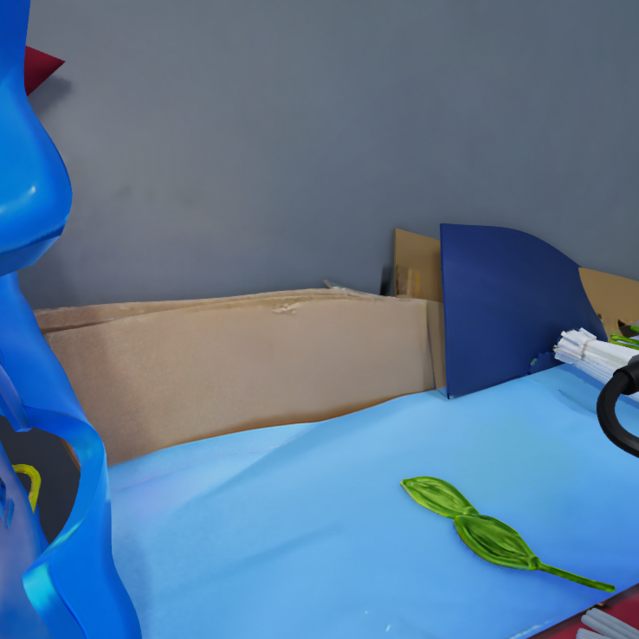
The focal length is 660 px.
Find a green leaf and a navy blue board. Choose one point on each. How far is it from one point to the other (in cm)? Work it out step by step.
Green leaf: pixel (444, 493), depth ~ 62.0 cm
Navy blue board: pixel (531, 303), depth ~ 85.3 cm
Difference across the image ~ 24.1 cm
Depth difference = 85.3 - 62.0 = 23.3 cm
Straight-line distance = sqrt(difference across the image**2 + depth difference**2) = sqrt(24.1**2 + 23.3**2) = 33.5 cm
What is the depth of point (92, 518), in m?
0.314
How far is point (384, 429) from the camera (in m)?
0.715
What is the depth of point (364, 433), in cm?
70.7
